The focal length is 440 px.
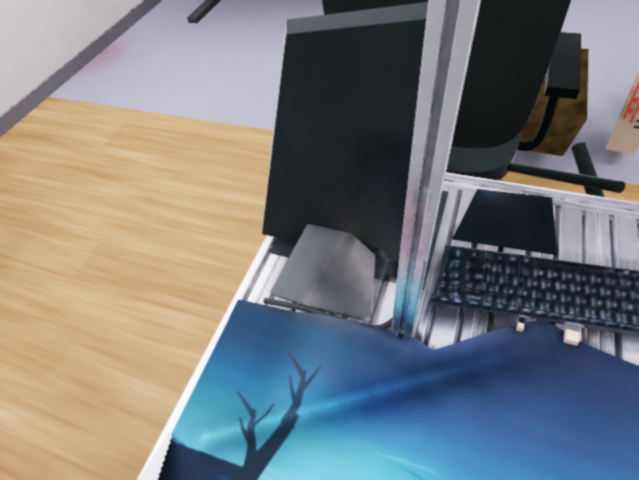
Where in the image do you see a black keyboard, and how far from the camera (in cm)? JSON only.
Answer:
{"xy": [531, 287], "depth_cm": 62.6}

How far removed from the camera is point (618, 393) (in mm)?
545

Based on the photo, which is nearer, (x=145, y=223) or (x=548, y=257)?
(x=548, y=257)

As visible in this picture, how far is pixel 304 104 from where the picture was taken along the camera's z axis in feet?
1.687

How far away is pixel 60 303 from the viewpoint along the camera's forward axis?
1.653 metres

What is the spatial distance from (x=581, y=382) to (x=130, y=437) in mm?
1246

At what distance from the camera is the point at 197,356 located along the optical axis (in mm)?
1459

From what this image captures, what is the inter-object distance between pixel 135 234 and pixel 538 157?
5.662 feet

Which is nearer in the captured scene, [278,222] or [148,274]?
[278,222]

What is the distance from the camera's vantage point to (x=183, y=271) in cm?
168.6

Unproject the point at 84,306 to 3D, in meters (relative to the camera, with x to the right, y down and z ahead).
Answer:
(-0.872, 0.246, 1.633)

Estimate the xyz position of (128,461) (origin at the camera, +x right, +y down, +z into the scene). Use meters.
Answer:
(-0.554, 0.641, 1.276)

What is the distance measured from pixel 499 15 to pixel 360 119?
0.501 meters

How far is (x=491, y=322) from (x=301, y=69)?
1.430ft

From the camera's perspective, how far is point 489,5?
800 mm

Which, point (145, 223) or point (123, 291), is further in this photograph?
point (145, 223)

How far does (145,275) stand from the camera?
1693 mm

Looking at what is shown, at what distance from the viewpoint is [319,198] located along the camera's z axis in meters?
0.637
